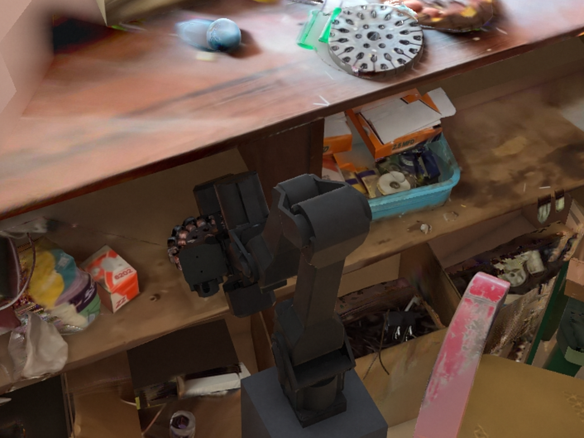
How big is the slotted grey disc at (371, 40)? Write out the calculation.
Physical size ≈ 12.1 cm
Edge pixels: (329, 35), (423, 47)
Apparent size = √((423 − 329)² + (47 − 35)²) = 95 px
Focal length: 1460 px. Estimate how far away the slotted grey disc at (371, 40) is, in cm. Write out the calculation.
Depth = focal length × physical size ÷ apparent size = 1460 × 12.1 ÷ 95 = 186.0 cm
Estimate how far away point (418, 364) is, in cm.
223.3
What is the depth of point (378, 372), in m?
2.201
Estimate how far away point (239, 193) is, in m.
1.801
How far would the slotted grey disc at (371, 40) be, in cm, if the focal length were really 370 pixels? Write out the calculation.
Depth = focal length × physical size ÷ apparent size = 370 × 12.1 ÷ 95 = 47.1 cm
